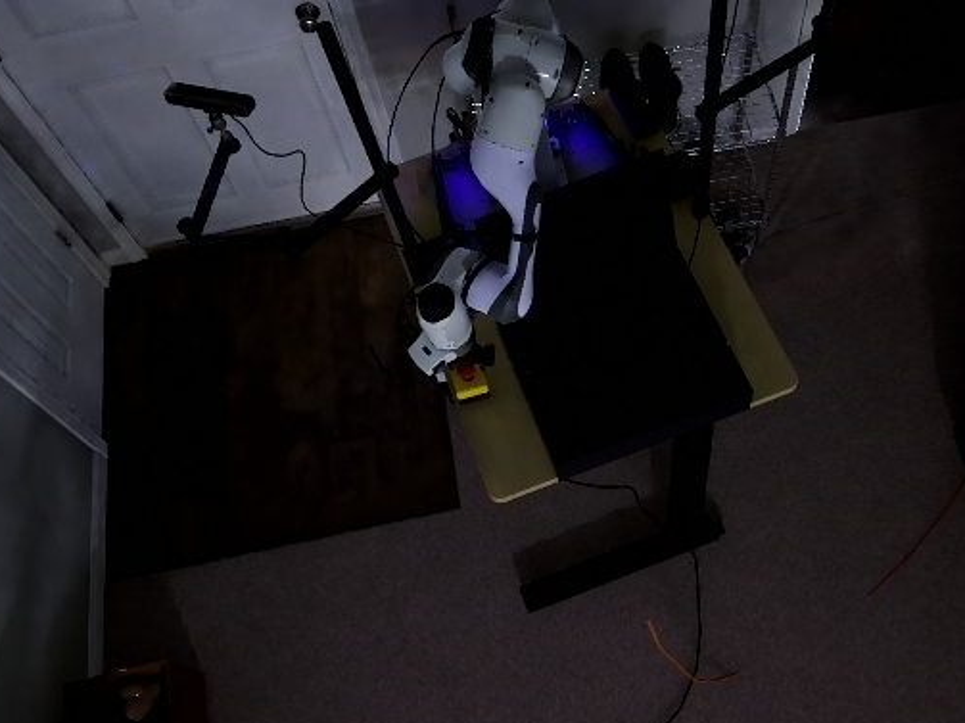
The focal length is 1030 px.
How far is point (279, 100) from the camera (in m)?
3.205
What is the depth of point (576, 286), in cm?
215.7
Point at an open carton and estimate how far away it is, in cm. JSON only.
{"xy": [148, 700], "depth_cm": 286.5}
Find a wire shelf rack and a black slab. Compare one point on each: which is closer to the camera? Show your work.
Wire shelf rack: pixel (776, 154), depth ~ 309.7 cm
Black slab: pixel (599, 223), depth ~ 206.2 cm
Depths: 206.2 < 309.7
Answer: black slab
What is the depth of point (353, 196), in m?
2.007
